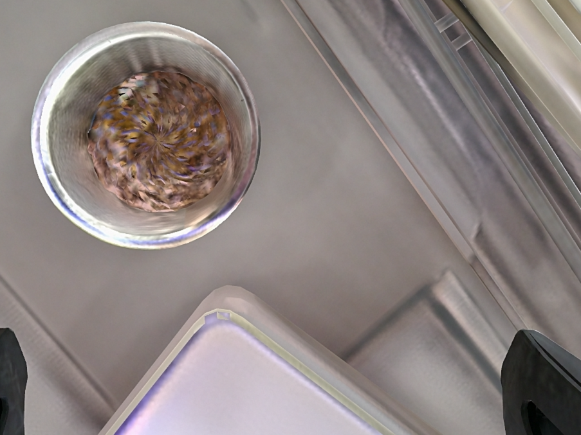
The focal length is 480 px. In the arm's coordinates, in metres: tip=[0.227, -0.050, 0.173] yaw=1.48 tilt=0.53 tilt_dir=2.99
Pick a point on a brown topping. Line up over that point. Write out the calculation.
Brown topping: at (164, 121)
Where the gripper would land: (244, 251)
Offset right in the picture ≈ -0.033 m
Offset up in the picture ≈ 0.056 m
Picture right, in the arm's axes = (cos(yaw), sin(yaw)) = (cos(1.48), sin(1.48)) = (0.091, 0.996)
Picture up, in the arm's axes = (-sin(yaw), cos(yaw)) = (-0.996, 0.091)
Move = offset right * picture right + offset up * picture up = -0.033 * (0.091, 0.996) + 0.056 * (-0.996, 0.091) = (-0.059, -0.028) m
Target = tip + move = (0.227, -0.050) + (-0.059, -0.028) = (0.168, -0.078) m
Length of the move = sqrt((-0.059)^2 + (-0.028)^2) = 0.065 m
Already lined up (within 0.02 m)? 0.065 >= 0.02, so no
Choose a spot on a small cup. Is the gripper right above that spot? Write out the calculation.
Small cup: at (94, 79)
Where the gripper would land: (244, 251)
Offset right in the picture ≈ -0.059 m
Offset up in the picture ≈ 0.071 m
Picture right, in the arm's axes = (cos(yaw), sin(yaw)) = (cos(1.48), sin(1.48)) = (0.091, 0.996)
Picture up, in the arm's axes = (-sin(yaw), cos(yaw)) = (-0.996, 0.091)
Move = offset right * picture right + offset up * picture up = -0.059 * (0.091, 0.996) + 0.071 * (-0.996, 0.091) = (-0.076, -0.052) m
Target = tip + move = (0.227, -0.050) + (-0.076, -0.052) = (0.151, -0.102) m
Length of the move = sqrt((-0.076)^2 + (-0.052)^2) = 0.092 m
Lined up (within 0.02 m)? 0.092 >= 0.02, so no
